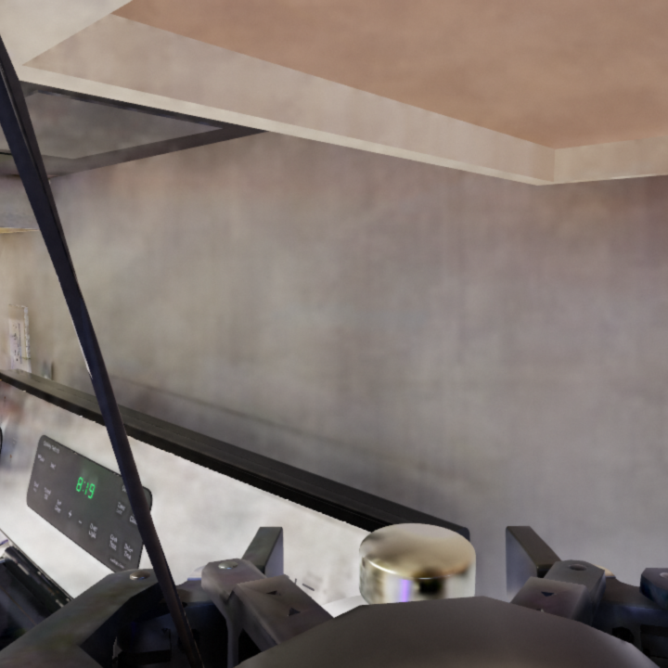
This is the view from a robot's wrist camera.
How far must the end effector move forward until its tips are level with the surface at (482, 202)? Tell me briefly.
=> The surface at (482, 202) is 20.4 cm ahead.
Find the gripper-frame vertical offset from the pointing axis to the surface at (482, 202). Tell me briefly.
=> Shift 15.9 cm up to line up.
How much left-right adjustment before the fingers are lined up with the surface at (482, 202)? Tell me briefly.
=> 6.7 cm to the right, approximately.
